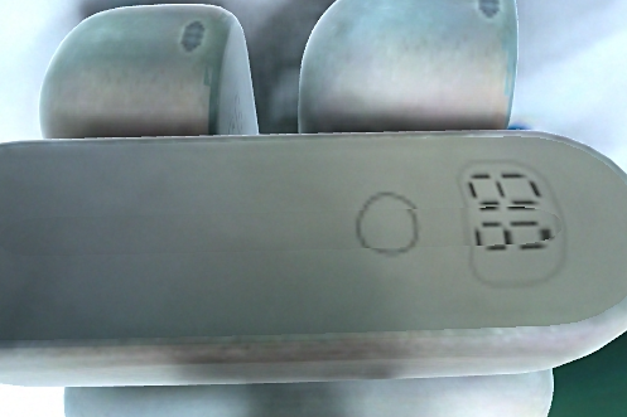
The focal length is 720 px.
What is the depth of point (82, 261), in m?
0.10
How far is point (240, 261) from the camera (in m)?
0.10
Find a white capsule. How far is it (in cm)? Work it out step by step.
Pixel: (234, 226)
Opposite edges: (288, 133), (294, 381)
Span in the image = sqrt((294 - 288)**2 + (381 - 133)**2) = 248 px
True span ~ 3.7 cm
Depth = focal length * true span / span in the image = 720 * 3.7 / 248 = 10.7 cm
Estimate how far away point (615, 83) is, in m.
0.16
